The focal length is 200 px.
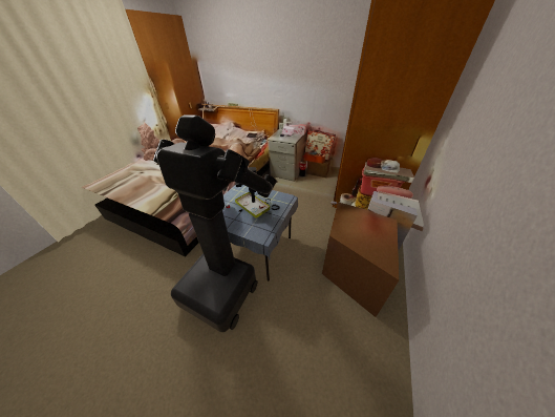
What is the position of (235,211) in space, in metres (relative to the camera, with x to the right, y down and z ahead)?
(-0.346, 0.026, 1.619)

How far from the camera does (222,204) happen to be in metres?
1.14

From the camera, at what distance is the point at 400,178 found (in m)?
1.65

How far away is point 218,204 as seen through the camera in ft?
3.62

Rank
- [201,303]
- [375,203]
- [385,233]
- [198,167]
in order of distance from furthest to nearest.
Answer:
[375,203] → [385,233] → [201,303] → [198,167]

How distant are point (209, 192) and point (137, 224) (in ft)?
4.91

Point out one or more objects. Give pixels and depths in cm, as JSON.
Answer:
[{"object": "gift bag", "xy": [321, 141], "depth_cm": 269.9}, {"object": "big brown box", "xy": [367, 270], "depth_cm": 134.9}, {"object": "shallow rectangular box", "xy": [249, 195], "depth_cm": 177.7}, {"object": "pink storage box", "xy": [366, 183], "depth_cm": 182.0}, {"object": "white carton", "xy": [411, 202], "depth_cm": 153.0}]

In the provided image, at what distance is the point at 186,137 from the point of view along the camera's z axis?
2.939 feet

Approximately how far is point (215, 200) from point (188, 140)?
33.5 cm

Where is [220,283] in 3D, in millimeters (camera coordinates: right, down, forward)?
(-408, 533, 1445)

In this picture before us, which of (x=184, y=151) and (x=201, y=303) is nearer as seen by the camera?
(x=184, y=151)

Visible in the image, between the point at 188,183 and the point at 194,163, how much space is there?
13.4 cm

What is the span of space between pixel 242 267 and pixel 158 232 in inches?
37.25

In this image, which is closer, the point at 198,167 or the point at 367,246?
the point at 198,167

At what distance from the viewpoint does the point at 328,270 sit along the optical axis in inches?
65.96

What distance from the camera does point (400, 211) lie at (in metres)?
1.51

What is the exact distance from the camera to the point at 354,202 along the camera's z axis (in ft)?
7.02

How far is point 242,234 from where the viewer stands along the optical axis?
142.8 centimetres
